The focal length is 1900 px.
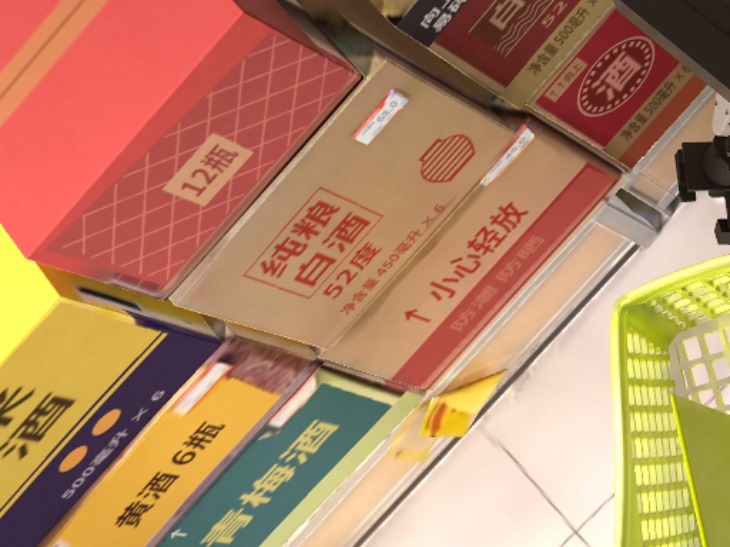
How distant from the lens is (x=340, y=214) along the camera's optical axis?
2.195m

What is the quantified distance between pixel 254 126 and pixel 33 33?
0.809ft

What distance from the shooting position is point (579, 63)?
7.599 ft

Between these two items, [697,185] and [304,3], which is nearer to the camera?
[304,3]

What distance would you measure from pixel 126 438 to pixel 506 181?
0.570 meters

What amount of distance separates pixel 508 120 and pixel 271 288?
1.218 feet

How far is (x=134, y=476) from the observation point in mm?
2338

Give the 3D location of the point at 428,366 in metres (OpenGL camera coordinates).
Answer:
(0.087, -0.128, -2.613)

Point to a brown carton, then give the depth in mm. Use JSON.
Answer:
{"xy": [361, 187], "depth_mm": 2182}

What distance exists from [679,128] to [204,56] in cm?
95.6

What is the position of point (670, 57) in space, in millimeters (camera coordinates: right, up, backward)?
(393, 278, -2448)

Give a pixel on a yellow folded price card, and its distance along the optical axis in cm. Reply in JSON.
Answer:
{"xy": [454, 410], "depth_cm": 267.6}

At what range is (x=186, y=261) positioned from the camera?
208.5 cm

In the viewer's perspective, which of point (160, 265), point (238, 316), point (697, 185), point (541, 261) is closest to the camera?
point (160, 265)

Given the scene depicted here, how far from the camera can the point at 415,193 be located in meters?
2.263

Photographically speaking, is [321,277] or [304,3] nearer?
[304,3]

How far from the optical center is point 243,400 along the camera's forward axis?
93.22 inches

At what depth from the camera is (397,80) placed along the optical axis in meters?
2.074

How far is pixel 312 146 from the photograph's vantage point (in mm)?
2065
